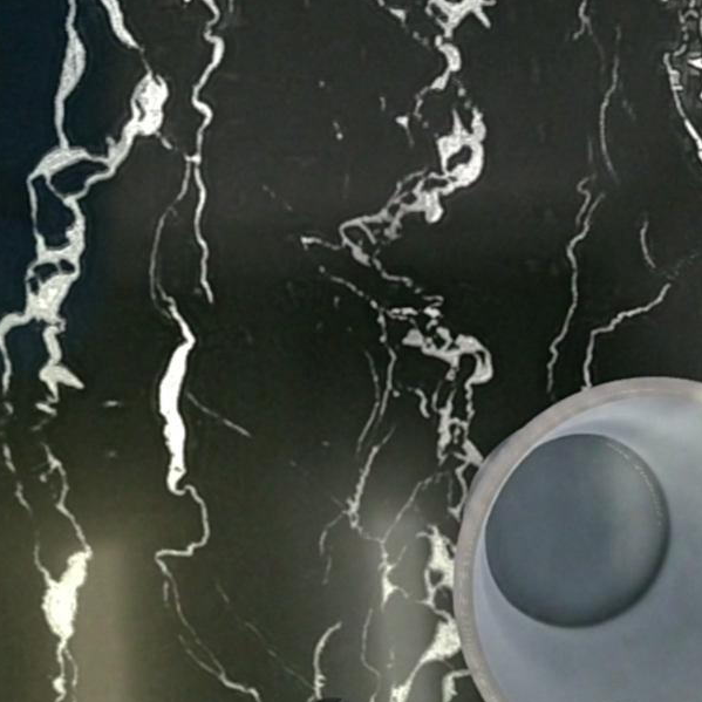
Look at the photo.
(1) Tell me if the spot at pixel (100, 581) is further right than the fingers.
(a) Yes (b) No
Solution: (b)
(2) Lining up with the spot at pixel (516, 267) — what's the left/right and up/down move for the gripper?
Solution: 1.7 centimetres right; 1.2 centimetres up
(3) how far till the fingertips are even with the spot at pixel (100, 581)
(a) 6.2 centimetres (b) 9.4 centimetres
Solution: (b)
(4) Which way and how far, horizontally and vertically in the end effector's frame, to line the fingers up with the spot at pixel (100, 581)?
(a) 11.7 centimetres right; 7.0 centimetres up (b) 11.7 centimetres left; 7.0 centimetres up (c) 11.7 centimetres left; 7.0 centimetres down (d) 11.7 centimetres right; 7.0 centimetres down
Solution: (c)
